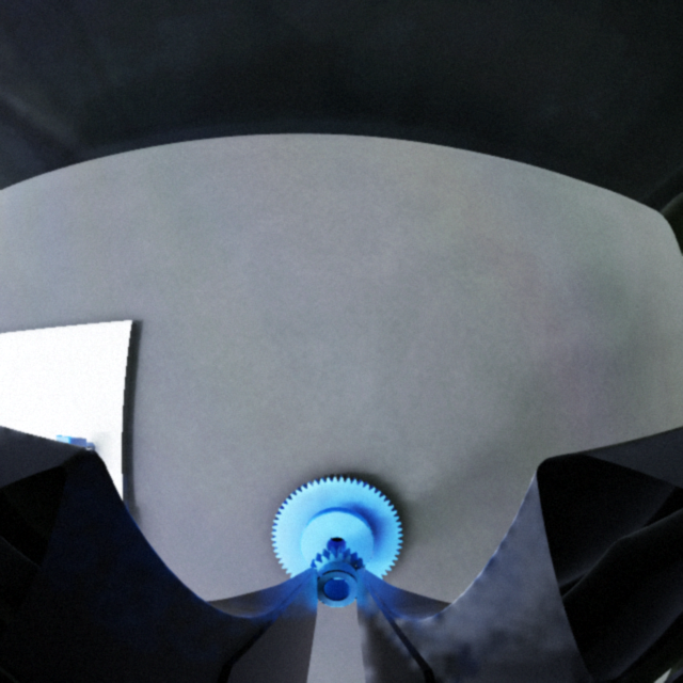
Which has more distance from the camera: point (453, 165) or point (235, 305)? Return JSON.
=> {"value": "point (453, 165)"}
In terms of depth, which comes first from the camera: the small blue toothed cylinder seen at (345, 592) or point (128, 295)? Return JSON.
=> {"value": "small blue toothed cylinder seen at (345, 592)"}
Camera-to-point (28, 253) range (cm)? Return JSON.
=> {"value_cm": 20}
